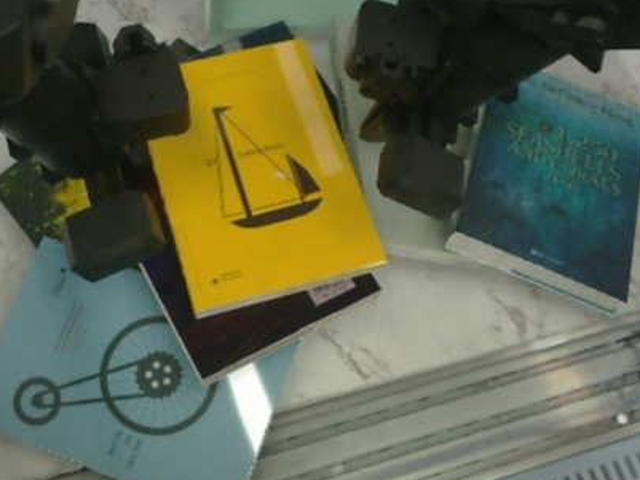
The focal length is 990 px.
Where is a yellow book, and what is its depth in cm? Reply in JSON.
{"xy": [238, 174], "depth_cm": 77.1}
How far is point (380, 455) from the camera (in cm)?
78.3
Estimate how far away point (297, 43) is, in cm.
83.2
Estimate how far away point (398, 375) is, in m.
0.807
